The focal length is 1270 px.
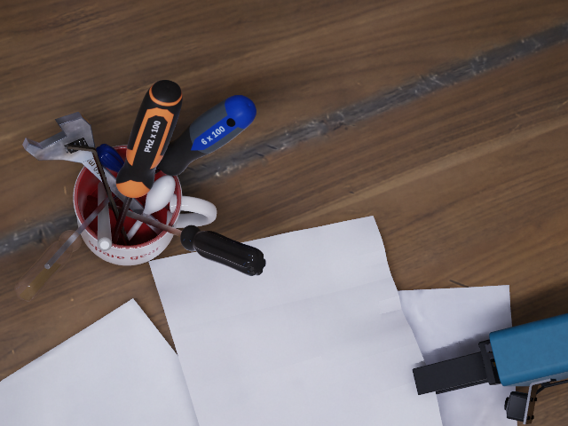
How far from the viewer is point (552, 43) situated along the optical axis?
1.297 meters

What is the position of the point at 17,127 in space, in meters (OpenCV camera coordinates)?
(-0.254, -0.081, 1.207)

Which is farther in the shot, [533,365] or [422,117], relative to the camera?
[422,117]

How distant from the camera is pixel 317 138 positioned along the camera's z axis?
124.1cm

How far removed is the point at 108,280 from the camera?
3.880 feet

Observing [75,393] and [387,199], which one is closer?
[75,393]

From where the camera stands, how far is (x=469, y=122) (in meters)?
1.265

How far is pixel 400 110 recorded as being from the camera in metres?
1.259

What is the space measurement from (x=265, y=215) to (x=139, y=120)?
21.7 centimetres

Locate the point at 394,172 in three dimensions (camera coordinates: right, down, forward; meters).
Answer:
(0.108, -0.040, 1.243)

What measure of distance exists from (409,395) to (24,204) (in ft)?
1.308

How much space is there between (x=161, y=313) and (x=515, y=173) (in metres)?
0.375

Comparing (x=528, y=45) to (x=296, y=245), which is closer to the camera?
(x=296, y=245)

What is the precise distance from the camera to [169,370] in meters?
1.166

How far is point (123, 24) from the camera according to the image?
124.5 cm

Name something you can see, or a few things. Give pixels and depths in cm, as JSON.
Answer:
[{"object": "white utensil", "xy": [162, 198], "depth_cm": 110.2}, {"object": "grey marker", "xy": [104, 229], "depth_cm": 108.6}, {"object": "black screwdriver", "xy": [193, 240], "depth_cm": 106.5}]

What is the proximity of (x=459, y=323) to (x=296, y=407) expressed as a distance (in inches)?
6.94

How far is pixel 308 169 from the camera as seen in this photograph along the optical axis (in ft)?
4.044
